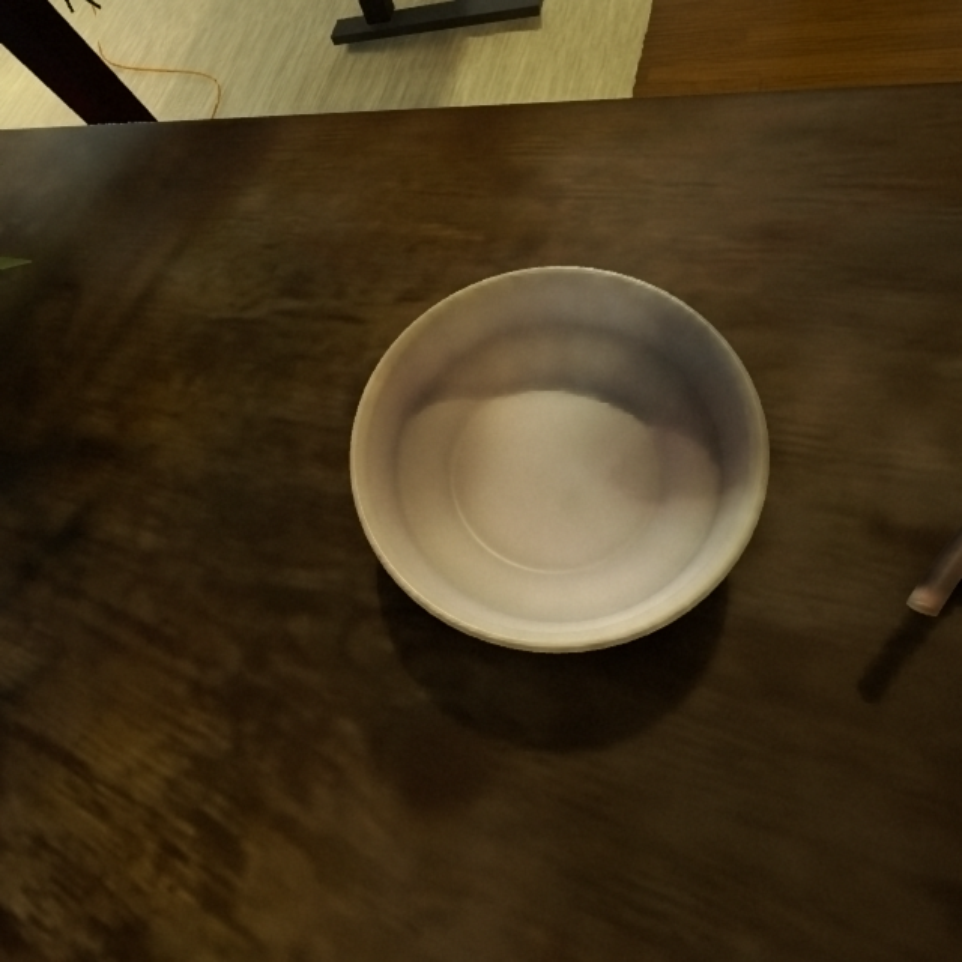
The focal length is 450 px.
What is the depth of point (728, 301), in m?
0.130
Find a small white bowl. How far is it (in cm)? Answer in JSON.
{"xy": [632, 409], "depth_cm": 12.2}
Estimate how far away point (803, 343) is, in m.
0.121
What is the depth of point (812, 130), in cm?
14.0
